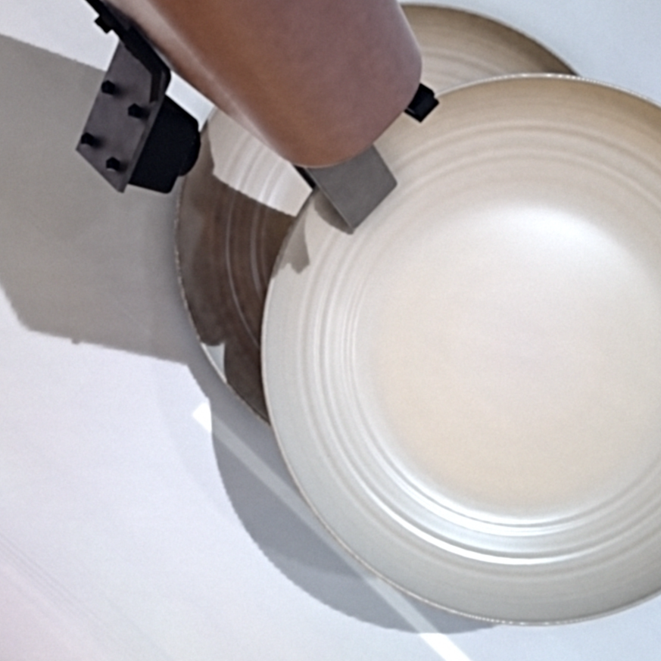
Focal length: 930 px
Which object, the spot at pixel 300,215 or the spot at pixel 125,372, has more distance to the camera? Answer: For the spot at pixel 300,215 versus the spot at pixel 125,372, the deeper object is the spot at pixel 125,372.
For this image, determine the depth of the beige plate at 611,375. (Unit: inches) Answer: The camera sees the beige plate at 611,375 at a depth of 13.6 inches.
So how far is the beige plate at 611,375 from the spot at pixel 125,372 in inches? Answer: The 3D distance between the beige plate at 611,375 and the spot at pixel 125,372 comes to 8.1 inches.
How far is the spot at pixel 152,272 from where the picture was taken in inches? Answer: The z-distance from the camera to the spot at pixel 152,272 is 16.2 inches.
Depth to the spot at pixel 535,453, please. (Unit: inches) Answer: By my estimate, the spot at pixel 535,453 is 13.5 inches from the camera.
